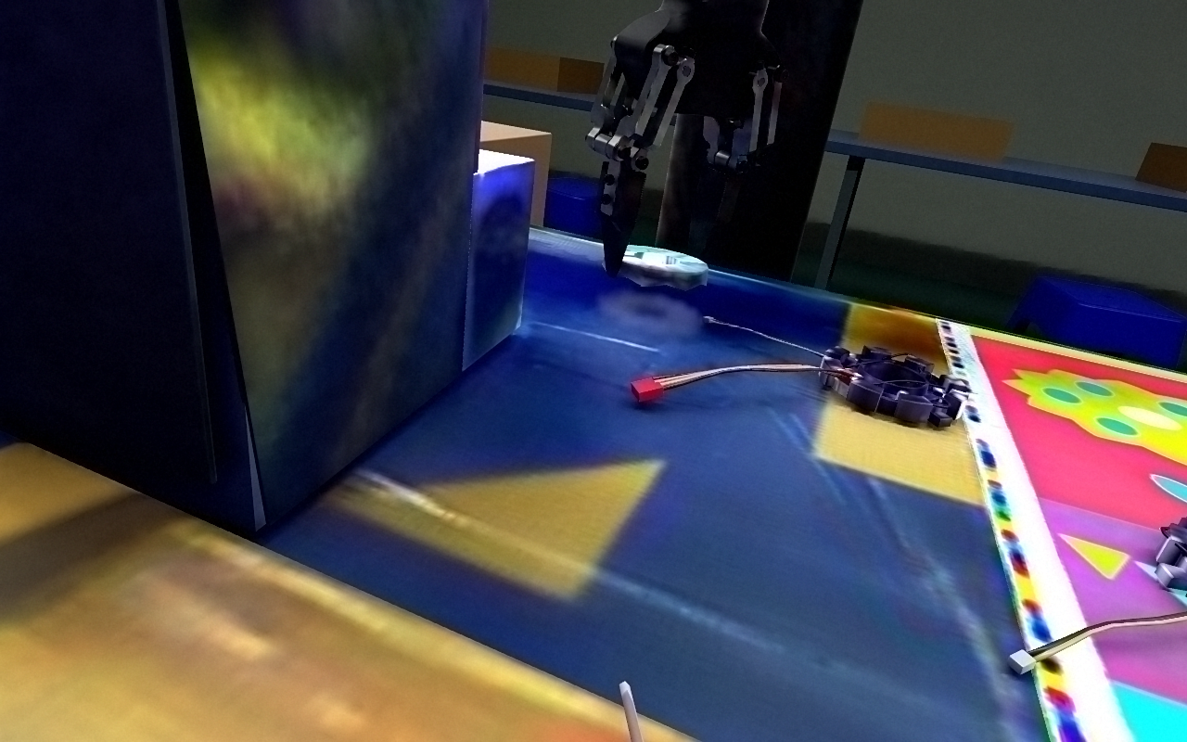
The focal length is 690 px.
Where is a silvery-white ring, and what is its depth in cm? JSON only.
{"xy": [673, 272], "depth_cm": 36.6}
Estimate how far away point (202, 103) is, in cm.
12.6
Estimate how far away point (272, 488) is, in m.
0.172
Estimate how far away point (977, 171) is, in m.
1.965
